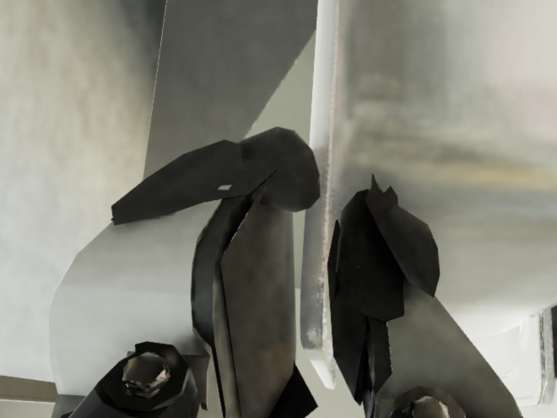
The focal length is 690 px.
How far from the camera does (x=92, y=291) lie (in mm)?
84

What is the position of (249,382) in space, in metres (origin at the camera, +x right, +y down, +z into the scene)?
(-0.004, 0.026, 0.107)

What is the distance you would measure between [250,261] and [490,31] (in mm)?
77

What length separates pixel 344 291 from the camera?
0.351 ft

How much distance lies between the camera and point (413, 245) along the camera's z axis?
0.104 meters

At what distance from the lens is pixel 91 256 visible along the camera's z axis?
0.278ft

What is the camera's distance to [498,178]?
13.2 cm

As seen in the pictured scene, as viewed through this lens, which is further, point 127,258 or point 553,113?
point 553,113

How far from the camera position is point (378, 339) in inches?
3.86

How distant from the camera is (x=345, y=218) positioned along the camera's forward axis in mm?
118

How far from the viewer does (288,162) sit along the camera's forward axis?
9.5 centimetres

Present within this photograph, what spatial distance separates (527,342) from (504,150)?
7.06 inches

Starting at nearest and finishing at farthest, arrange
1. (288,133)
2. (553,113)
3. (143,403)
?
(143,403)
(288,133)
(553,113)

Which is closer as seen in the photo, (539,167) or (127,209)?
(127,209)

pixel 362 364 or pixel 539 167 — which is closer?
pixel 362 364

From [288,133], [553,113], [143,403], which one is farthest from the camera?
[553,113]

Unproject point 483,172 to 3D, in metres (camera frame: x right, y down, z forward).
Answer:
(0.040, -0.007, 0.132)

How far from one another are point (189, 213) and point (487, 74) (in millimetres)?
74

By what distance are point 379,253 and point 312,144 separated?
0.071ft

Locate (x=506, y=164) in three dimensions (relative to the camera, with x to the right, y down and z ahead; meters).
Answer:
(0.045, -0.009, 0.132)

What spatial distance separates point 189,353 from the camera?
8.5 centimetres
